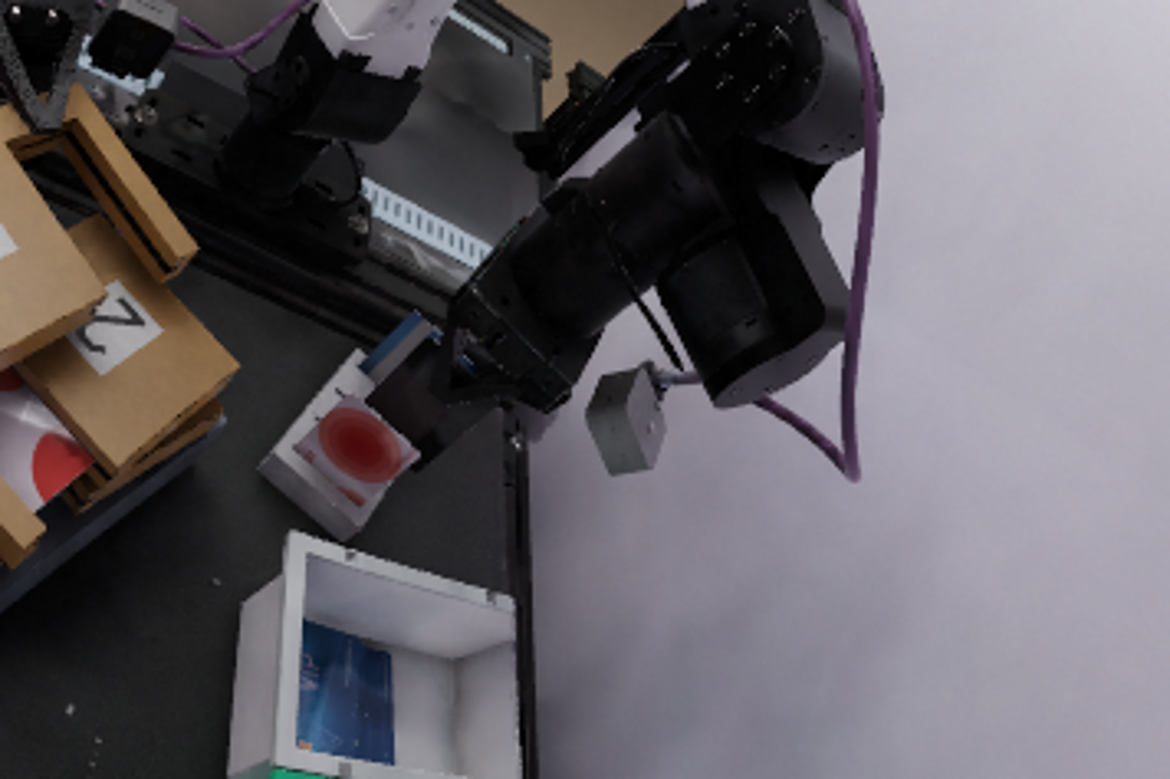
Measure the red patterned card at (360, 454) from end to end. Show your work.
Real size ~ 5.3 cm
Edges: (323, 417), (389, 482)
Size in the image = sqrt((389 - 323)**2 + (482 - 417)**2) = 93 px
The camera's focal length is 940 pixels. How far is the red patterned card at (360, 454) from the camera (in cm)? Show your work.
Depth = focal length * real size / size in the image = 940 * 5.3 / 93 = 53.6 cm
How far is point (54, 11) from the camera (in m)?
0.392
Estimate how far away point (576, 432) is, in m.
0.771
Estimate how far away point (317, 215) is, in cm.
66.1
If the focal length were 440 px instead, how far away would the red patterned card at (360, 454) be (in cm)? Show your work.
Depth = focal length * real size / size in the image = 440 * 5.3 / 93 = 25.1 cm
